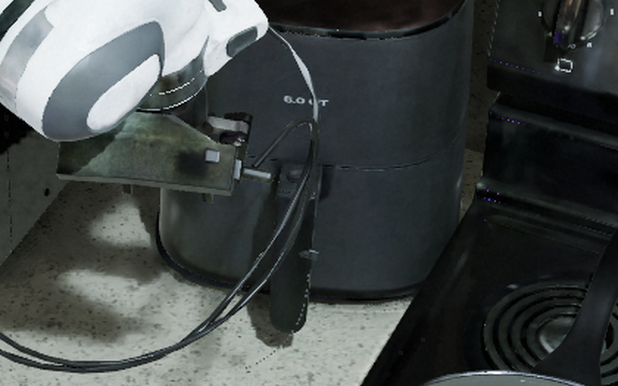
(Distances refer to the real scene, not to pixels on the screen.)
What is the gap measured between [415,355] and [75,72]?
508 millimetres

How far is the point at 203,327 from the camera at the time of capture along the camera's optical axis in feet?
6.677

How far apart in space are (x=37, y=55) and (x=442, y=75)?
0.482 metres

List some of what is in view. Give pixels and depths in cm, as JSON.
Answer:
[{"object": "black stove knob", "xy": [565, 12], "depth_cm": 222.1}, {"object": "black frying pan", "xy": [592, 324], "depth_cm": 216.1}]

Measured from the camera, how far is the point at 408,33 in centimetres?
219.6

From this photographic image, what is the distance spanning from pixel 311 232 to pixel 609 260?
24.9 centimetres

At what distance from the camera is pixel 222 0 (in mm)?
2019

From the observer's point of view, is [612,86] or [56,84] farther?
[612,86]

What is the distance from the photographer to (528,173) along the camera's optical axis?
237.4 centimetres

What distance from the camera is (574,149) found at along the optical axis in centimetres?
234.0

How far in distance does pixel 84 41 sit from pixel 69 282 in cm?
55.3

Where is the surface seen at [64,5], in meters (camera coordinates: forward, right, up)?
(1.867, -0.170, 0.130)

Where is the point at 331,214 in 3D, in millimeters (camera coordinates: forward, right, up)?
(2297, 19, -18)

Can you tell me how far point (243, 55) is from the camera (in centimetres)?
221.6

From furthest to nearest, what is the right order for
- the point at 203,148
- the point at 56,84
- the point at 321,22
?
1. the point at 321,22
2. the point at 203,148
3. the point at 56,84

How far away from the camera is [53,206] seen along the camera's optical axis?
2462 mm

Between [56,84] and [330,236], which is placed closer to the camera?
[56,84]

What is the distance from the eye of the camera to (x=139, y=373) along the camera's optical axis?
228.7cm
